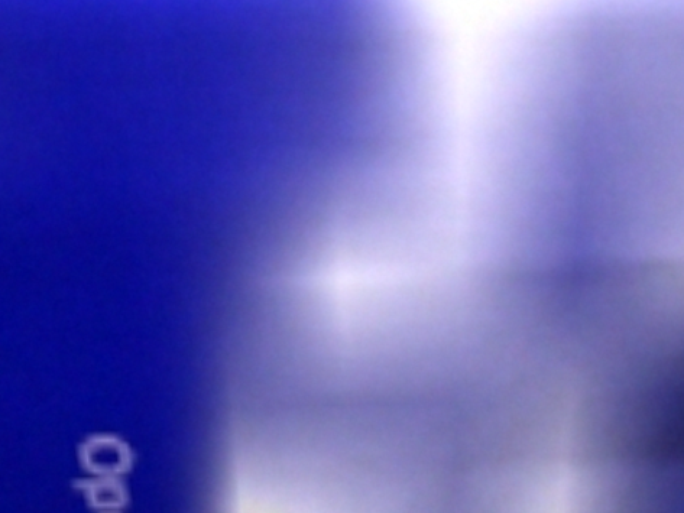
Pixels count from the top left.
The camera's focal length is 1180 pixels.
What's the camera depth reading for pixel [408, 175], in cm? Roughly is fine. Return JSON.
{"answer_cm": 7}
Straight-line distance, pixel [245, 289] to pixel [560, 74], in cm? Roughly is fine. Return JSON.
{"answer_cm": 2}
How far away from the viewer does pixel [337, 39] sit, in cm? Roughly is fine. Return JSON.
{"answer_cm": 6}
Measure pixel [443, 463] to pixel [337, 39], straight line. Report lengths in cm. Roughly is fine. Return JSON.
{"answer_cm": 3}
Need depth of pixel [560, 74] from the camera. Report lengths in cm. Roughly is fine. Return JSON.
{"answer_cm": 6}
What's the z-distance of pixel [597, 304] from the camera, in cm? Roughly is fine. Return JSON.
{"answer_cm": 7}
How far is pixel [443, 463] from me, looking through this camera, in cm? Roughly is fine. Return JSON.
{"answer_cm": 7}
